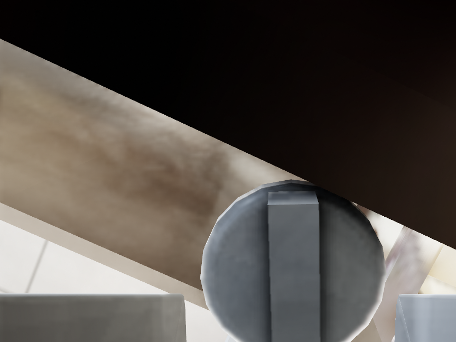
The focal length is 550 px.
how far till the fingertips are even with the stove knob located at (275, 245)
Measure in millimeters. Just the number.
8
To reach pixel (247, 278), how far do I go left or right, up or down, forward or back (millimeters)?
7 to the left, then 3 up, then 18 forward
Sighting down the gripper, is the stove knob located at (275, 245) within 30 mm of that line?
yes
how should u move the fingers to reach pixel (245, 292) (side, height, depth)
Measure in millimeters.
7 to the left, then 0 up, then 18 forward
Which way should you move, and how far in each direction, so you point directly at pixel (338, 284) (millimeters)?
9 to the right, then 2 up
